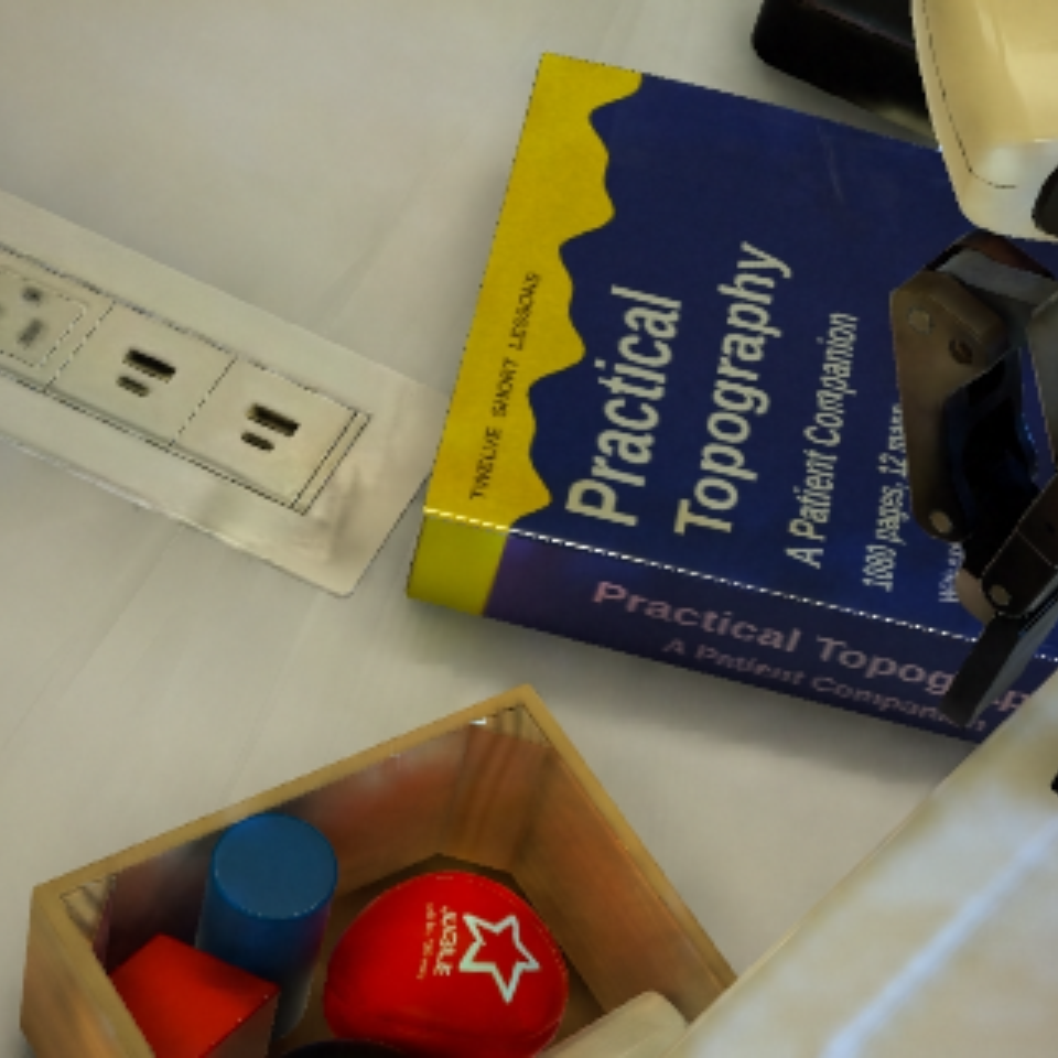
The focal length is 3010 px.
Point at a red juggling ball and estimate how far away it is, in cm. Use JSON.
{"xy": [490, 1003], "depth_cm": 69.0}
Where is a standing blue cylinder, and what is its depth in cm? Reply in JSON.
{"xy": [282, 884], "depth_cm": 68.0}
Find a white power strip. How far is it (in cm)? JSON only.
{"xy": [120, 398], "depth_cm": 83.2}
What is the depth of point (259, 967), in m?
0.689
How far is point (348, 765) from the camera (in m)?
0.705
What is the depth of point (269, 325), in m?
0.862
